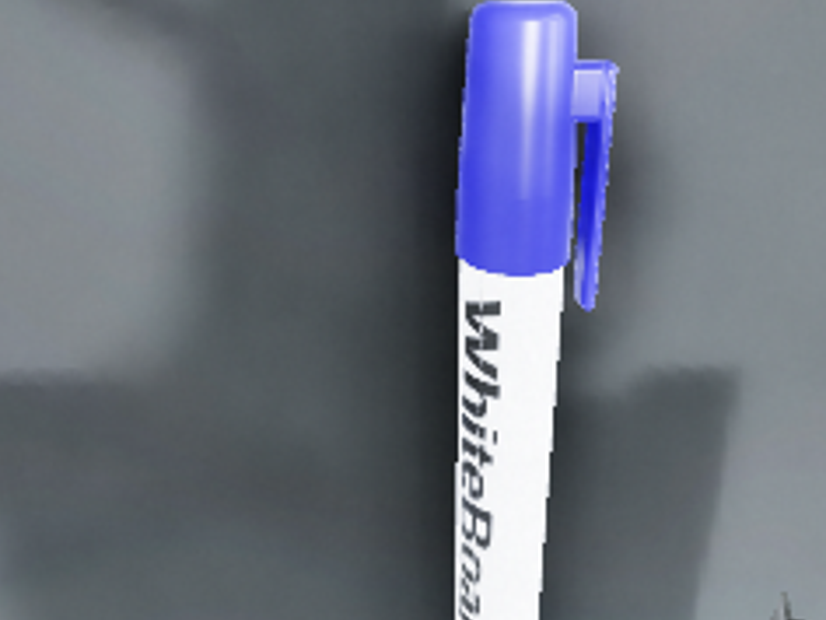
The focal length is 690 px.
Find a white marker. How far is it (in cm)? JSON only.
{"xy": [523, 373], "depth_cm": 10.8}
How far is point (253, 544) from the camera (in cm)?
14.3
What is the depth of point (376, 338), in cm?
12.5
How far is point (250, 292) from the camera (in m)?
0.12
